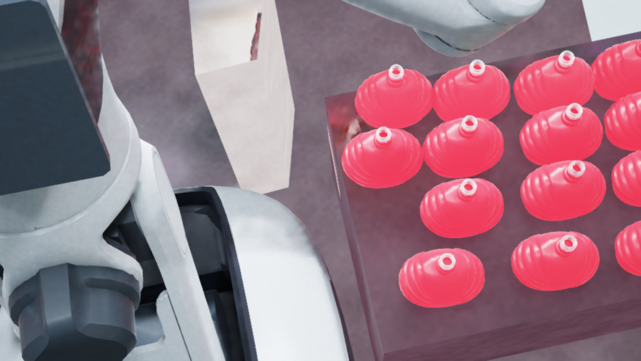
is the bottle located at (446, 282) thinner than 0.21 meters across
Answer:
Yes
